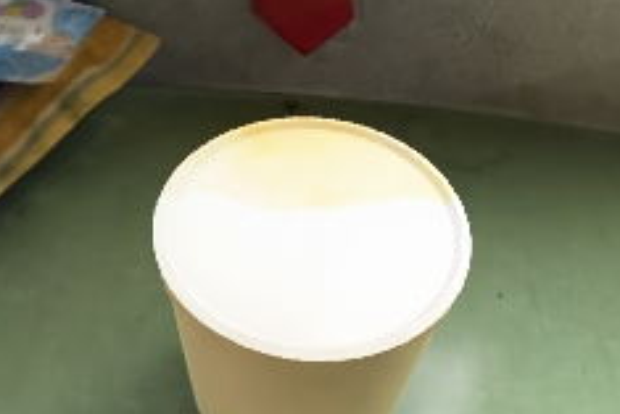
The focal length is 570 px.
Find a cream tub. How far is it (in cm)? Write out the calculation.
Location: (249, 249)
Edge pixels: (177, 327), (469, 246)
Span in the image = sqrt((469 - 177)^2 + (327 - 246)^2) = 303 px
Physical span ≈ 7.9 cm
Distance = focal length * physical span / span in the image = 570 * 7.9 / 303 = 14.9 cm
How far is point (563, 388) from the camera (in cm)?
21.7
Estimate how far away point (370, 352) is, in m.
0.123
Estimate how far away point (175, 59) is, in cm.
33.0
